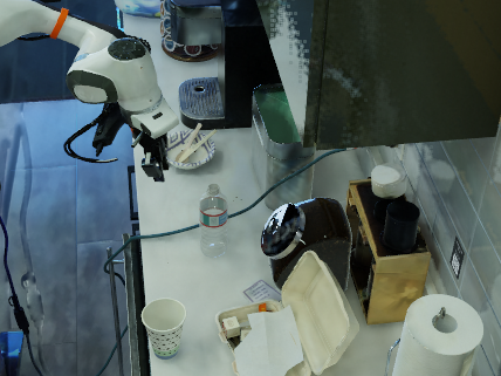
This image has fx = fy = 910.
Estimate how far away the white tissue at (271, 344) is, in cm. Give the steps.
Real size ≈ 14.1 cm
Opposite edges: (234, 352), (299, 339)
Apparent size = √((299 − 234)² + (352 − 339)²) = 66 px
Depth = focal length × real size ÷ apparent size = 910 × 14.1 ÷ 66 = 194.4 cm
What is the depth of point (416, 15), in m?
1.38
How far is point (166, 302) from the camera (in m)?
1.87
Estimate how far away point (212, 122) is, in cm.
249.1
